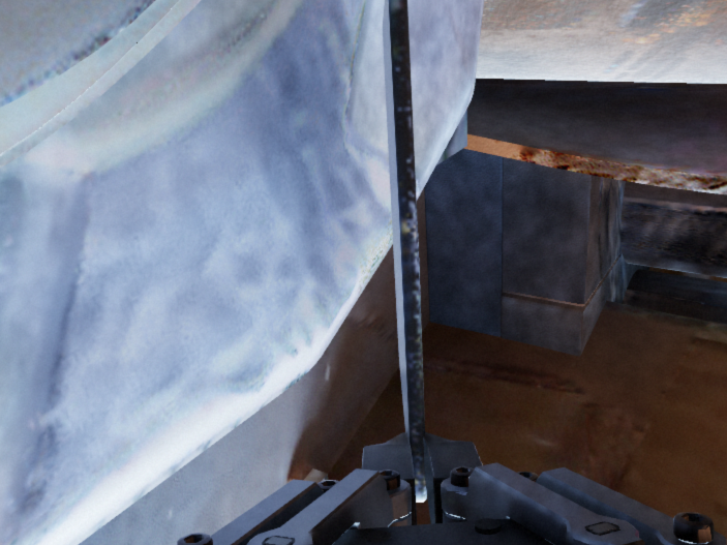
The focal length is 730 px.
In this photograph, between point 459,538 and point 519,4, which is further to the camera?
point 519,4

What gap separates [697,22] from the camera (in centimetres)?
42.8

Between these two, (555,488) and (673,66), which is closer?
(555,488)

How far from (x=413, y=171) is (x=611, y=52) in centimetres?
35.1

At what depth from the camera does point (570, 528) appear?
0.387 feet

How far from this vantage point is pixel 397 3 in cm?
17.7

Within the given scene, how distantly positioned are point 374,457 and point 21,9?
12.9 centimetres

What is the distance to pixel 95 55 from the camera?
171 mm

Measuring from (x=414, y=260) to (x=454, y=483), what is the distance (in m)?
0.06

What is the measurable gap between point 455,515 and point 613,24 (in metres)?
0.38

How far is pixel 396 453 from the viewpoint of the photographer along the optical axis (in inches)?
7.31

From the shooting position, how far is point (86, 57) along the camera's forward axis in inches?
6.62

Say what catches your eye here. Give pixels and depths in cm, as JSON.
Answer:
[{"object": "dark rectangular slab", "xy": [402, 78], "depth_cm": 18.0}]

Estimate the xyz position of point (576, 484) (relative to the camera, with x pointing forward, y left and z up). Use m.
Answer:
(0.136, -0.040, -0.039)

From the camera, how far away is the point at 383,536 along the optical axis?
0.13 metres

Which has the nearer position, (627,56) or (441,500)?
(441,500)

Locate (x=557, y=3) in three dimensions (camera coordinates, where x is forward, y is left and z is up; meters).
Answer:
(0.453, -0.120, 0.166)

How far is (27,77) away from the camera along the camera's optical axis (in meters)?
0.16
